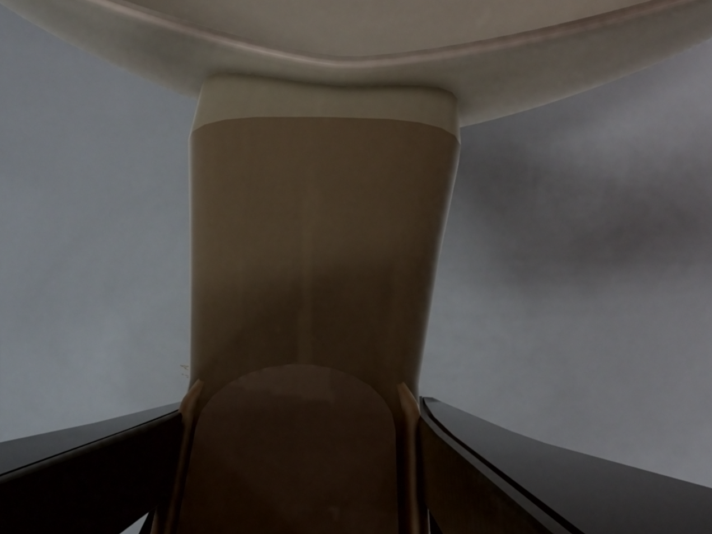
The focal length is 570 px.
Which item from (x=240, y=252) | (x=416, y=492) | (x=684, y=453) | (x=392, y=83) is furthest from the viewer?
(x=684, y=453)

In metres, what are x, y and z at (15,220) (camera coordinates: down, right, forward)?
(-0.021, -0.152, 0.253)

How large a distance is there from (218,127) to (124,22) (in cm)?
3.5

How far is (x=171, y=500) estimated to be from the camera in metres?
0.062

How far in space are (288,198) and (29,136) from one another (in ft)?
0.781

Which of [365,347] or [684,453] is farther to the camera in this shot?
[684,453]

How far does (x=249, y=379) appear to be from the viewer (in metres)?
0.069

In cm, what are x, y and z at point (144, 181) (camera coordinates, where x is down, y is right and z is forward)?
(-4.0, -9.8, 26.2)

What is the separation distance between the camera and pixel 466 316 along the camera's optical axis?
235 mm

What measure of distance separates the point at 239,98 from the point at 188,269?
144 millimetres

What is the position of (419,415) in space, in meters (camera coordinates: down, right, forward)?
(0.018, 0.008, 0.069)

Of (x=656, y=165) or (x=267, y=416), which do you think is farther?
(x=656, y=165)

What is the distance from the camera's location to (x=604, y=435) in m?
0.216

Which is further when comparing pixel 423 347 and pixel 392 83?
pixel 392 83

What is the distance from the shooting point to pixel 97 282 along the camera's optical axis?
241 millimetres

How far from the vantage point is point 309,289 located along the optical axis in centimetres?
7.8

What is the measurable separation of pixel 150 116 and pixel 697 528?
0.944 feet

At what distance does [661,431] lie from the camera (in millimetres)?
217

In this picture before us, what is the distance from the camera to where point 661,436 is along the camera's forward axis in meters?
0.216

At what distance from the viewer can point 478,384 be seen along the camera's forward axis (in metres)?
0.224

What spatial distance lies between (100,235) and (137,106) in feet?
0.234

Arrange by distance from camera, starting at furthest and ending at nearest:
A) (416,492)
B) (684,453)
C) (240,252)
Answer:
(684,453)
(240,252)
(416,492)

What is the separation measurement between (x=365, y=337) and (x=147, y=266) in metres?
0.194
